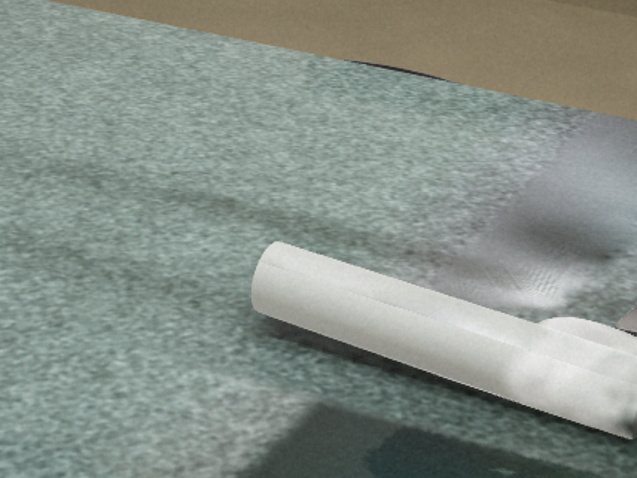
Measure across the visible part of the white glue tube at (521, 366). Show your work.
Real size: about 1.6 cm
Opposite edges: (510, 400), (536, 323)
Size in the image = sqrt((536 - 510)^2 + (400 - 323)^2) = 81 px
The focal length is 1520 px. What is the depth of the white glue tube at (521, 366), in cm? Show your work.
Distance from the camera = focal length * real size / size in the image = 1520 * 1.6 / 81 = 30.0 cm
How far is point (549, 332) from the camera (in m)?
0.307
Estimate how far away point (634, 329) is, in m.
0.331
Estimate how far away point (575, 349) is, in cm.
30.2
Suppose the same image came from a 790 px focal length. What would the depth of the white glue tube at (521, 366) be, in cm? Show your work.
Distance from the camera = focal length * real size / size in the image = 790 * 1.6 / 81 = 15.6 cm
